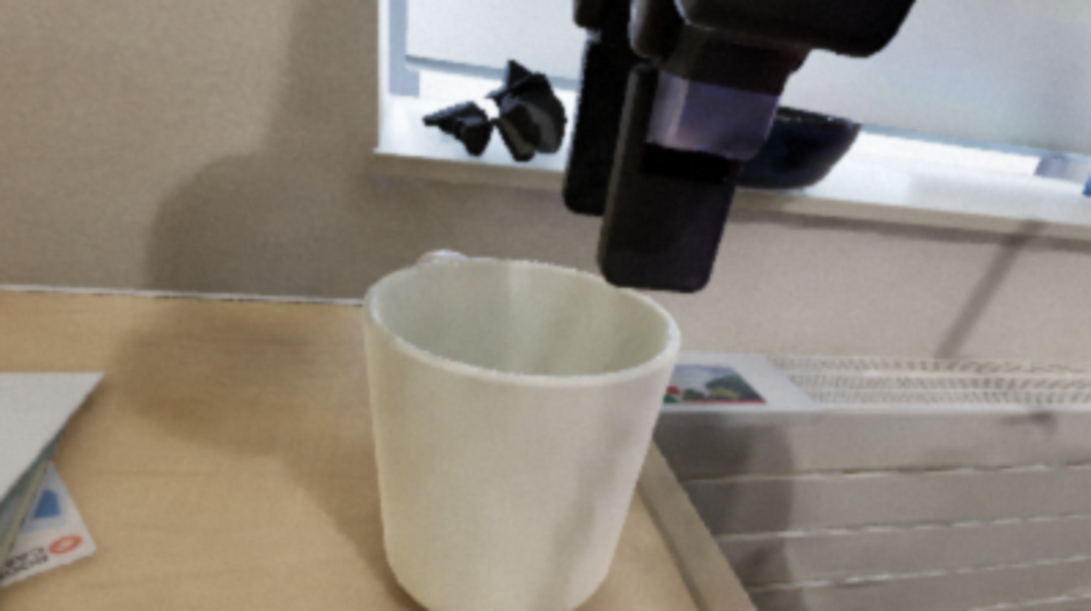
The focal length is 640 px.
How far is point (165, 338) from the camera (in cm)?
34.7
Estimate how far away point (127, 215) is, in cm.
48.0
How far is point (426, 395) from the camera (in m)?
0.157
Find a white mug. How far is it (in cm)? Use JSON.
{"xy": [524, 458], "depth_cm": 16.1}
